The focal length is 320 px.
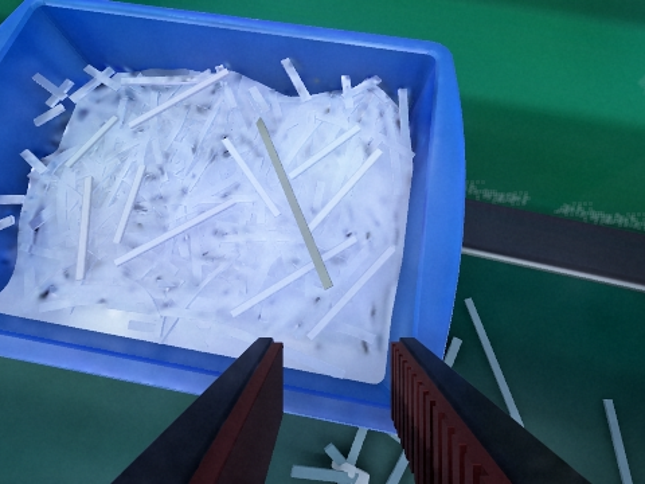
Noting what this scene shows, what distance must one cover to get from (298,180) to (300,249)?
0.038 meters

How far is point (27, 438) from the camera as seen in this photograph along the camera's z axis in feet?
0.595

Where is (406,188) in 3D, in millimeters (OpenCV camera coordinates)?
(43, -27, 161)

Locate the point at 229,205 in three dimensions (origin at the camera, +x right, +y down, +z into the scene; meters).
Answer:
(-0.050, -0.020, 0.172)

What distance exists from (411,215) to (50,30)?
233mm

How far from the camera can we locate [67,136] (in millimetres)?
195

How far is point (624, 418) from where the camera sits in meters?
0.177

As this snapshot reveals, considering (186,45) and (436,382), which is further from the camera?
(186,45)

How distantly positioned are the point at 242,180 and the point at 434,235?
0.112 metres

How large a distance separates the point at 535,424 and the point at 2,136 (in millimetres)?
332

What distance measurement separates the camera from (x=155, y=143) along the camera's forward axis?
186 mm

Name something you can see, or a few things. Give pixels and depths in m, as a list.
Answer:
- thin white strip [81, 241]: 0.162 m

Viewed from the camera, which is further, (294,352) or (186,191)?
(186,191)

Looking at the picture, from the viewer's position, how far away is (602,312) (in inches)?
7.71

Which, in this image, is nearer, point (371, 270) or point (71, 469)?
point (371, 270)

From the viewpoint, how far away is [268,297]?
5.97 inches

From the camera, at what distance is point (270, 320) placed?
15.2 cm

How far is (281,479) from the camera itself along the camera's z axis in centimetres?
17.2
